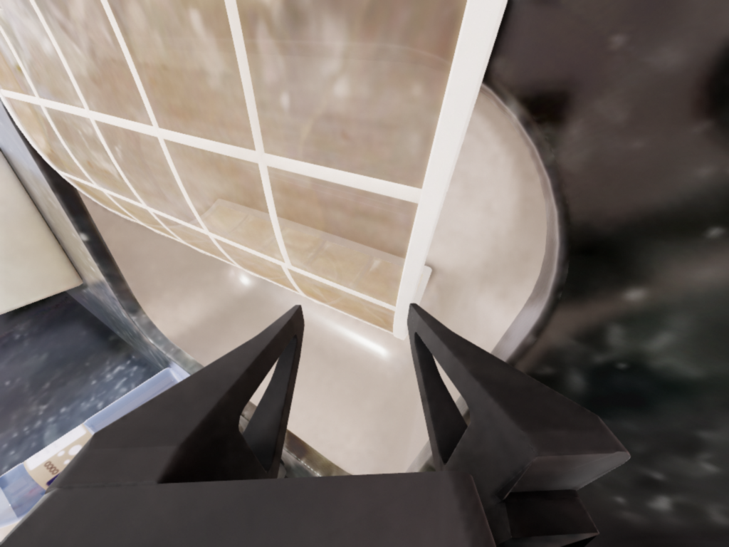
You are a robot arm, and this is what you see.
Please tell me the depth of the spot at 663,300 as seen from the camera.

~60 mm

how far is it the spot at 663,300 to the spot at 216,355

~486 mm

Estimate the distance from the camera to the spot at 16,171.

~299 mm

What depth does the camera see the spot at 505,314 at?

~119 mm

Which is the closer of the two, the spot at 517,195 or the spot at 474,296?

the spot at 517,195

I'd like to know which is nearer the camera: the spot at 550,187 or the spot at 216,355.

the spot at 550,187

